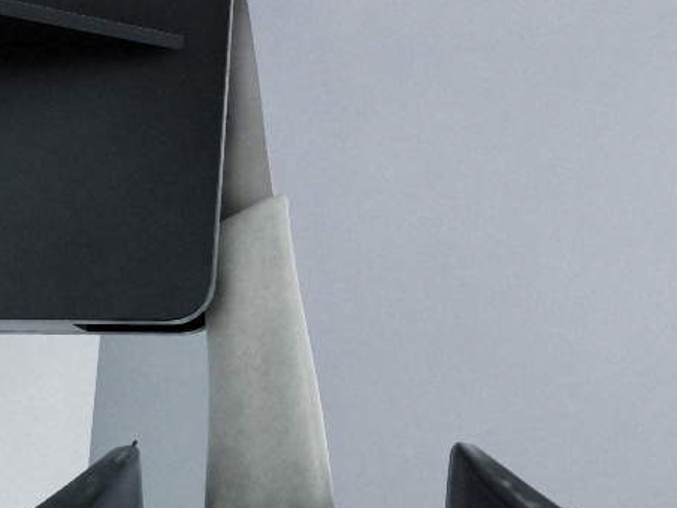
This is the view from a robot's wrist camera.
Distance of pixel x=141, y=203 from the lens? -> I'd say 11.8 centimeters.
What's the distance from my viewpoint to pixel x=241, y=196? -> Approximately 13.1 centimeters.
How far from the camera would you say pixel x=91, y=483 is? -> Around 9.0 centimeters.
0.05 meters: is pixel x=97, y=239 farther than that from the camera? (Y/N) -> Y
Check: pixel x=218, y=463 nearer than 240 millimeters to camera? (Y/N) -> Y
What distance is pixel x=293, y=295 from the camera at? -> Approximately 11.8 centimeters.
